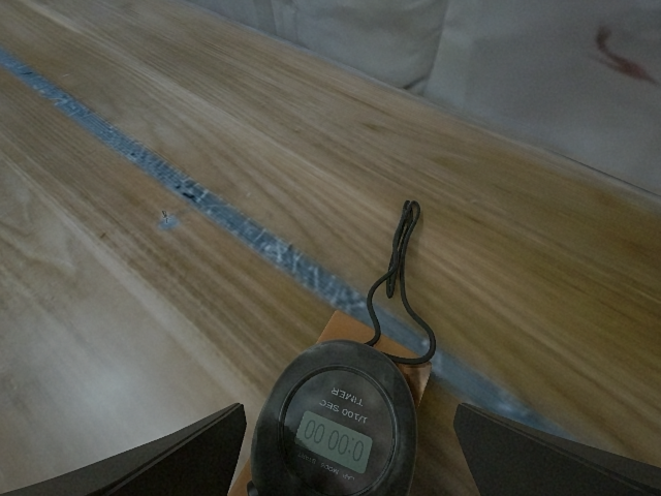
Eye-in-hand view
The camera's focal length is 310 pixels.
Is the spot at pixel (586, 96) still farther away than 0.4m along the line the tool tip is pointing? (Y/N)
N.
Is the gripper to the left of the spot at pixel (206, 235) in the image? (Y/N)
N.
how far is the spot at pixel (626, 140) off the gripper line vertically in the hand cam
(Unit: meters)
Up 0.068m.
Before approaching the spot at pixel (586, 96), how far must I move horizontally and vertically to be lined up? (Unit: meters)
Right 0.209m, then up 0.101m.
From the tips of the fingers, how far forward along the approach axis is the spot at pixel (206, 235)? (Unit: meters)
0.143m.
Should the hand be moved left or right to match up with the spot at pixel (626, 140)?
Right.
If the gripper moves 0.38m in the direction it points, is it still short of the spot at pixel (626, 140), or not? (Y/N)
N.
